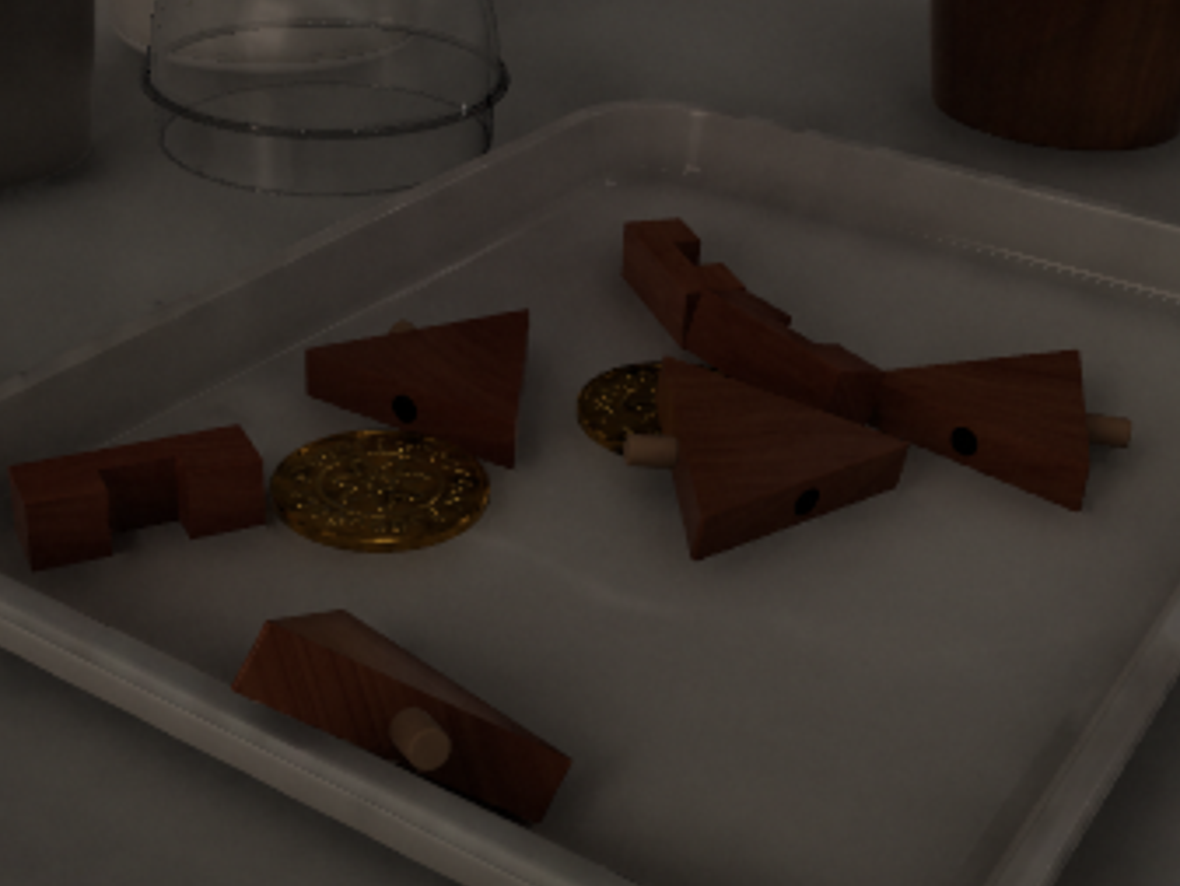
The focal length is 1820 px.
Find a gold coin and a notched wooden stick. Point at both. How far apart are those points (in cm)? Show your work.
Gold coin: at (435, 502), depth ≈ 28.4 cm
Notched wooden stick: at (138, 478), depth ≈ 27.3 cm
Difference across the image ≈ 4.5 cm
Depth difference = 28.4 − 27.3 = 1.1 cm
Distance = √(difference across the image² + depth difference²) = √(4.5² + 1.1²) = 4.6 cm
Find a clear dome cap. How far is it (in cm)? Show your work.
Location: (351, 96)
Edge pixels: (158, 0), (489, 0)
Apparent span = 489 − 158 = 331 px
Physical span ≈ 7.5 cm
Depth = focal length × physical span ÷ apparent span = 1820 × 7.5 ÷ 331 = 41.2 cm
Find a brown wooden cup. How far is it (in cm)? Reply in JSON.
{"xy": [1038, 50], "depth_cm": 44.1}
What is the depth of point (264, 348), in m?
0.33
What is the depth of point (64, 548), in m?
0.27
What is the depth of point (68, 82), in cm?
40.3
